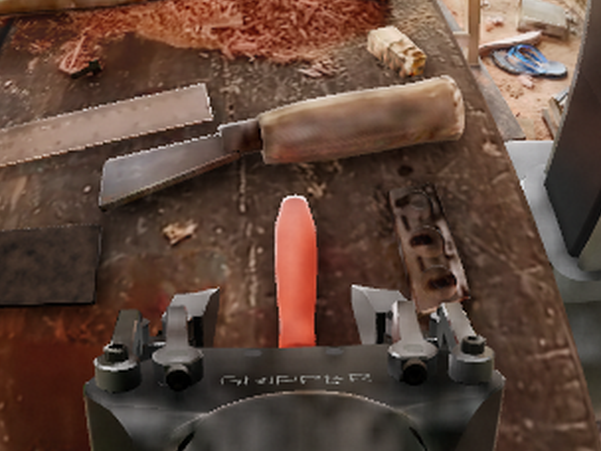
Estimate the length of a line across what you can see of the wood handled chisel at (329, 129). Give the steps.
Real span: about 22.3 cm
Opposite edges: (102, 176), (462, 103)
Span in the image = sqrt((462 - 102)^2 + (176 - 103)^2) = 367 px
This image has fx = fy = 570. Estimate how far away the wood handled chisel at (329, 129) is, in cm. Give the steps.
Distance from the camera = focal length * real span / span in the image = 570 * 22.3 / 367 = 34.6 cm
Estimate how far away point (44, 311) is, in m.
0.29
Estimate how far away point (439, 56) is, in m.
0.41
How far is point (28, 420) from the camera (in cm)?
24.6
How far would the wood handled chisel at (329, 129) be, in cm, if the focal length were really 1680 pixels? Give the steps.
Distance from the camera = focal length * real span / span in the image = 1680 * 22.3 / 367 = 102.1 cm
